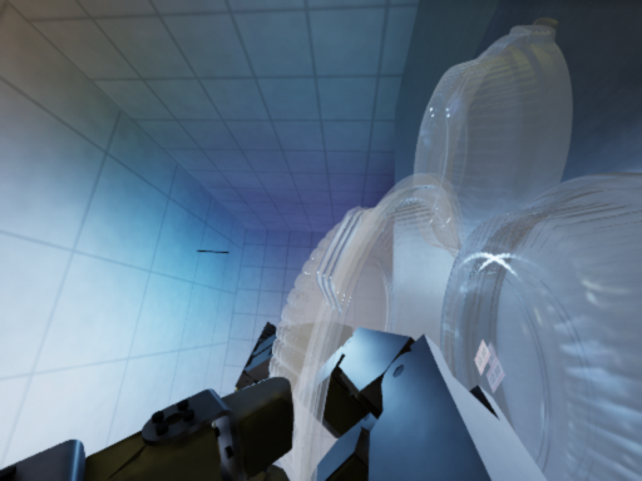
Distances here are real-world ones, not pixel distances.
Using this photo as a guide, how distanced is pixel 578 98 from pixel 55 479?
327mm

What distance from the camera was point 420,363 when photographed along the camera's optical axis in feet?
0.216

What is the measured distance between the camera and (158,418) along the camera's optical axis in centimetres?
9.7

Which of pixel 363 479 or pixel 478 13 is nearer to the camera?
pixel 363 479

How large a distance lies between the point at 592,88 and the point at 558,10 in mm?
90

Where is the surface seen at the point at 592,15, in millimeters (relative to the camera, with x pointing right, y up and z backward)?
(185, 153, -189)

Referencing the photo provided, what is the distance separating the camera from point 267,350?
0.370m

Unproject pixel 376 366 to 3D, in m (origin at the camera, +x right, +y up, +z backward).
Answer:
(0.017, -0.038, -0.084)

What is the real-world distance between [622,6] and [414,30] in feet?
2.768

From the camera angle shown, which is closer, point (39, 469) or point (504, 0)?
point (39, 469)

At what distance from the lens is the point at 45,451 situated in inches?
3.36

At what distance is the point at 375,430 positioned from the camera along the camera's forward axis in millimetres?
60

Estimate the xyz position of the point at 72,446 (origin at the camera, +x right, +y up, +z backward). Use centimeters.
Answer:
(-7.8, -6.4, -8.7)

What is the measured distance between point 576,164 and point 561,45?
101 mm

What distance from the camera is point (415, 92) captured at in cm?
78.0

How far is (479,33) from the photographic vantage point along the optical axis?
1.239ft

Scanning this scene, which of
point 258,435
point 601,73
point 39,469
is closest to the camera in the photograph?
point 39,469

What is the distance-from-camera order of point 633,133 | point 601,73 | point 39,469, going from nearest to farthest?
point 39,469
point 633,133
point 601,73

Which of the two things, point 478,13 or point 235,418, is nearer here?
point 235,418

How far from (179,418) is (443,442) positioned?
97mm

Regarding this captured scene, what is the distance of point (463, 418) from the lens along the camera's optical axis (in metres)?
0.044

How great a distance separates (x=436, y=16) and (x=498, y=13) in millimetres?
355

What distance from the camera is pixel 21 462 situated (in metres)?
0.082
